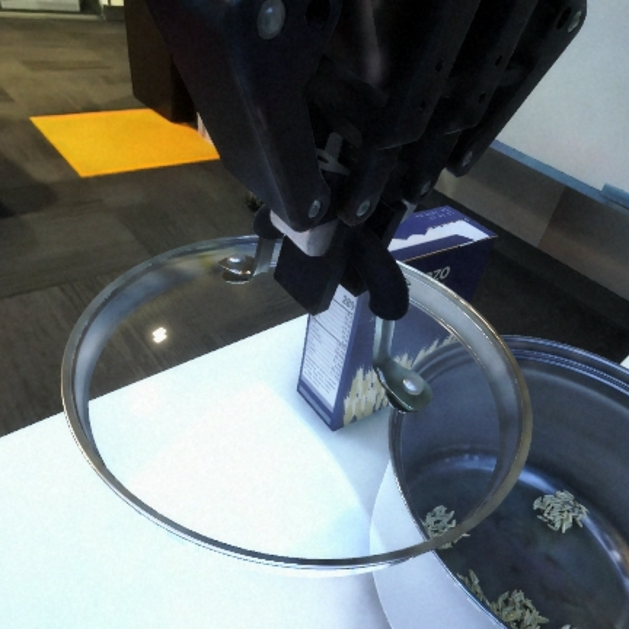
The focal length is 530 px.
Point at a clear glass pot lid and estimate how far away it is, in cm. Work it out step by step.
Position in the image: (173, 389)
Endpoints: (186, 546), (403, 262)
Span in pixels = sqrt((403 - 186)^2 + (546 - 262)^2) = 357 px
Actual span: about 9.7 cm
Distance from the camera = focal length * actual span / span in pixels = 530 * 9.7 / 357 = 14.4 cm
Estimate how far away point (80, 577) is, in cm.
25.8
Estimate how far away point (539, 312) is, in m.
1.67
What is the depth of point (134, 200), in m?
1.82
